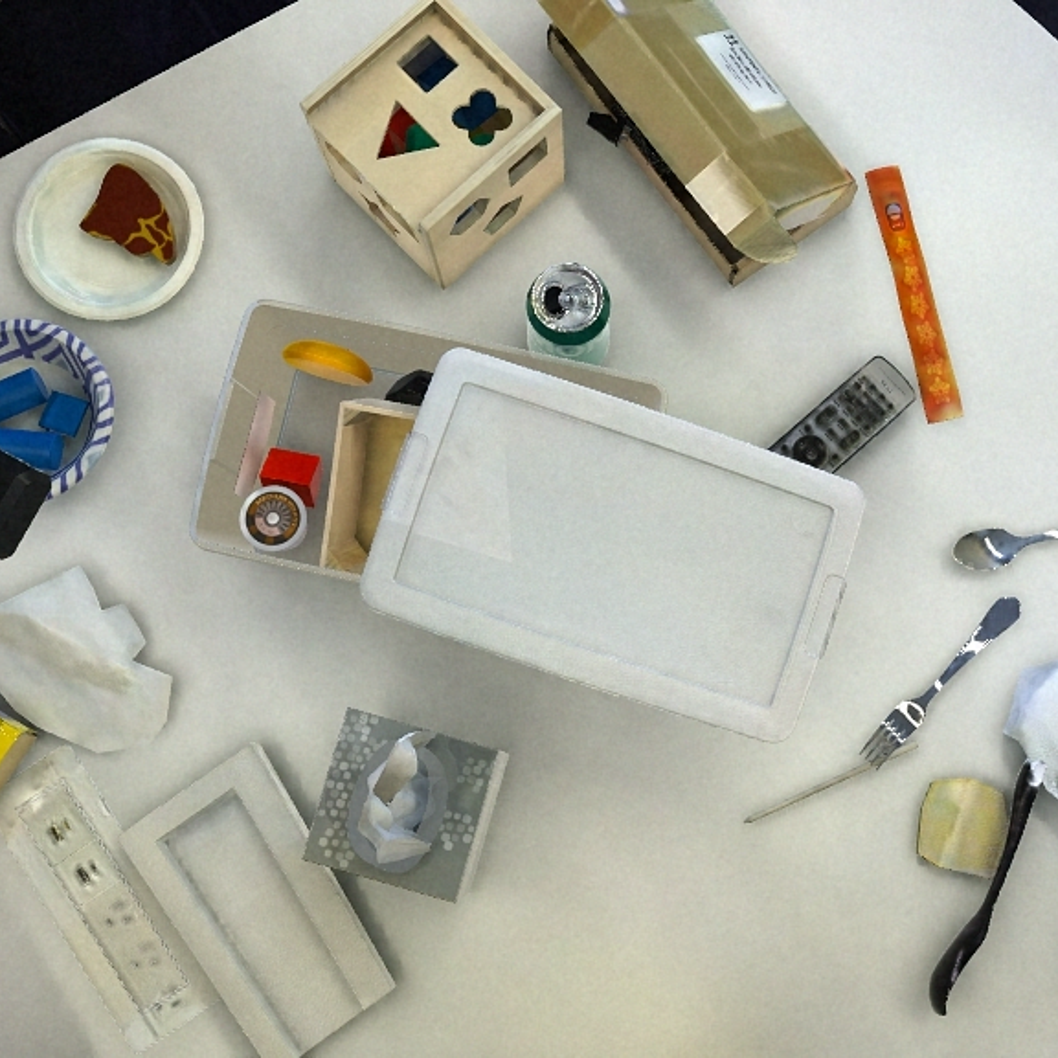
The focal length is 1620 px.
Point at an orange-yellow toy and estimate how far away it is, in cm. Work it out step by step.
Location: (348, 368)
Endpoints: (286, 347), (372, 375)
Apparent size = sqrt((372 - 286)^2 + (375 - 347)^2) = 90 px
Actual size ≈ 6.9 cm
Depth = focal length * actual size / apparent size = 1620 * 6.9 / 90 = 124.2 cm
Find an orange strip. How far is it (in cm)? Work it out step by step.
Location: (891, 215)
Endpoints: (882, 167), (946, 420)
Apparent size = sqrt((946 - 882)^2 + (420 - 167)^2) = 261 px
Actual size ≈ 22.1 cm
Depth = focal length * actual size / apparent size = 1620 * 22.1 / 261 = 137.2 cm
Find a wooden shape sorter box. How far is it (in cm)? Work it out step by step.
Location: (379, 78)
Endpoints: (361, 48), (517, 222)
Apparent size = sqrt((517 - 361)^2 + (222 - 48)^2) = 234 px
Actual size ≈ 18.8 cm
Depth = focal length * actual size / apparent size = 1620 * 18.8 / 234 = 130.2 cm
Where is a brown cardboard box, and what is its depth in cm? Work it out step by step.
Location: (673, 54)
Endpoints: (631, 155), (756, 58)
Apparent size = sqrt((756 - 631)^2 + (155 - 58)^2) = 158 px
Actual size ≈ 12.8 cm
Depth = focal length * actual size / apparent size = 1620 * 12.8 / 158 = 131.2 cm
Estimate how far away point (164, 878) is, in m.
1.219
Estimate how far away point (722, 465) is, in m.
1.189
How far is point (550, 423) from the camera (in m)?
1.185
